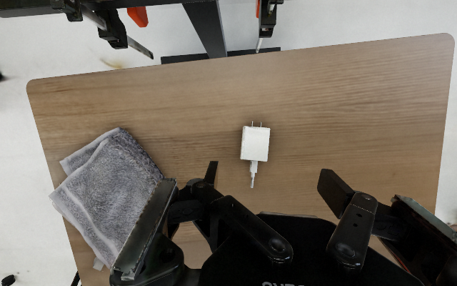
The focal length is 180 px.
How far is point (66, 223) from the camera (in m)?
0.326
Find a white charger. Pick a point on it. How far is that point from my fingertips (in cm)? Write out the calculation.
Where the fingertips would meet: at (265, 168), depth ~ 17.1 cm
White charger: at (252, 136), depth ~ 26.0 cm
Ahead = object depth - fingertip depth = 26.0 - 17.1 = 8.9 cm
Right of the fingertips ~ -0.1 cm
Down from the fingertips ~ -3.3 cm
Distance = sqrt(ahead**2 + right**2 + down**2) = sqrt(8.9**2 + (-0.1)**2 + (-3.3)**2) = 9.5 cm
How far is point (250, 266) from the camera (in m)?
0.068
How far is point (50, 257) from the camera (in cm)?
119.0
